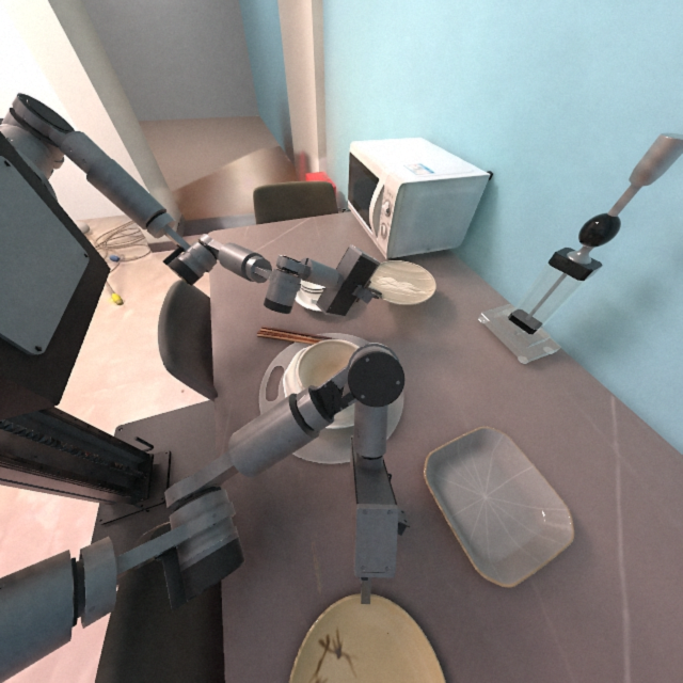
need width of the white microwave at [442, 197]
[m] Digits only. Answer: 0.53
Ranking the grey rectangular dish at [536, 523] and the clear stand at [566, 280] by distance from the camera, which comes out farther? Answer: clear stand
